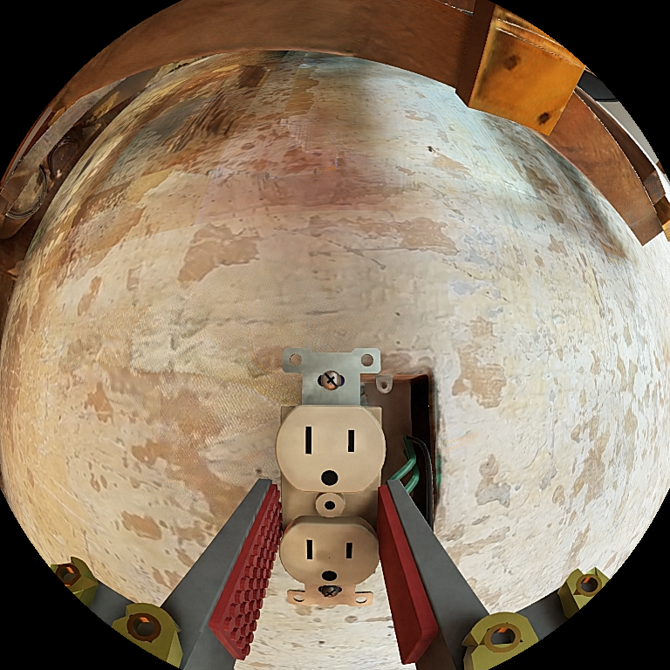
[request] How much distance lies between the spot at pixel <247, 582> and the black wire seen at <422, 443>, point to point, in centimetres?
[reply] Roughly 12.3 cm
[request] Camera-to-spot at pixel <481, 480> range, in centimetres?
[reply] Roughly 12.1 cm
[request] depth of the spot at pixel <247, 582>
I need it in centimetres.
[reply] Roughly 3.3 cm
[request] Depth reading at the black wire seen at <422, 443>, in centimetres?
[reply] Roughly 13.4 cm
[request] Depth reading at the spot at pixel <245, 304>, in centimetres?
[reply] Roughly 15.4 cm
